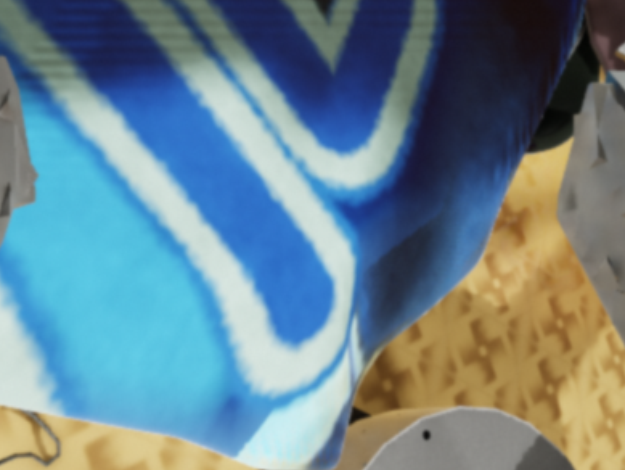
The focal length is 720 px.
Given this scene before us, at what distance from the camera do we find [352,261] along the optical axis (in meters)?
0.228

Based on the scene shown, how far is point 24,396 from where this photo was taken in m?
0.192

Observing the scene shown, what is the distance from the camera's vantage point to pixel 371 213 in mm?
233

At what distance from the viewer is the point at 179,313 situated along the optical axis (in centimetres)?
19.6

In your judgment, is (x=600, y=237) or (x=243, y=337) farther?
(x=243, y=337)

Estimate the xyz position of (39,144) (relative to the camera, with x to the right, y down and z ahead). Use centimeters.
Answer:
(-6.6, -2.2, 18.0)

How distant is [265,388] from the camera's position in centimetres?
22.2

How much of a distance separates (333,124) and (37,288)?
3.98 inches

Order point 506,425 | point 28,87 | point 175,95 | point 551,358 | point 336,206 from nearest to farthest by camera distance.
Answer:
point 28,87, point 175,95, point 336,206, point 506,425, point 551,358

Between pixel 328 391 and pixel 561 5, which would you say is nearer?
pixel 328 391

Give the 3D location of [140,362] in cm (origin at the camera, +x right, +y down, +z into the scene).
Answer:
(-4.6, 3.4, 19.8)

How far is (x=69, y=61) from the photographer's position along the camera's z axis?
18.9 cm

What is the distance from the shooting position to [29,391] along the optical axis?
0.192 metres

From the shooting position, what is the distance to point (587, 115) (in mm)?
64

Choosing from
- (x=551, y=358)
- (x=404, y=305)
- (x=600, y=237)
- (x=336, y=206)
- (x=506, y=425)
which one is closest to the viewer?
(x=600, y=237)

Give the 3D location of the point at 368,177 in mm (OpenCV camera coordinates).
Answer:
(18, -19, 234)

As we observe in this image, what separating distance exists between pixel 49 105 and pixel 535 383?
1.482m

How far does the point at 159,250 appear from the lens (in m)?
0.190

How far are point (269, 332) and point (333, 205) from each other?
4.4 centimetres

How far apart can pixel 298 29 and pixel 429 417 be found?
0.772 meters

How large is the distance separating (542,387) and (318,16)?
4.713 ft

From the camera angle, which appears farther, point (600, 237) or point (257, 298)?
point (257, 298)

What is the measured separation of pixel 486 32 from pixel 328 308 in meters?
0.133
